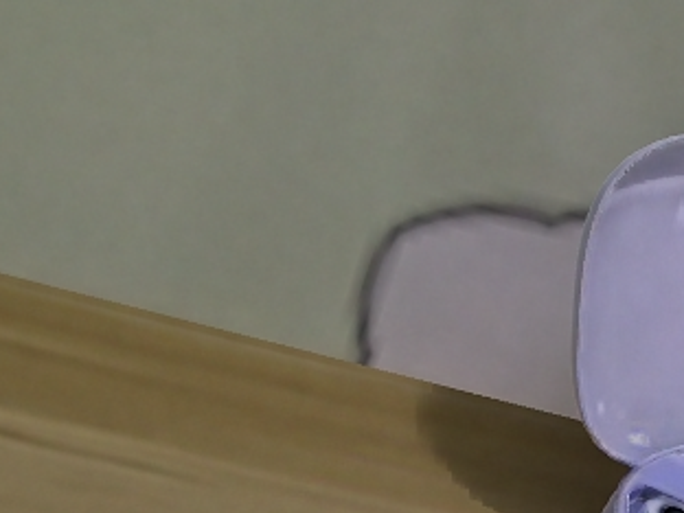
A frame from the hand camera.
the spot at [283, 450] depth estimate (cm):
40.9
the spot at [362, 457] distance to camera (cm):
41.5
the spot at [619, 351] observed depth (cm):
39.3
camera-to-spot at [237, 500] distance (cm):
38.8
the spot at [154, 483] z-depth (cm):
38.6
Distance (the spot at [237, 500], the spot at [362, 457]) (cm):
5.0
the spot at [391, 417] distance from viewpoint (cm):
43.2
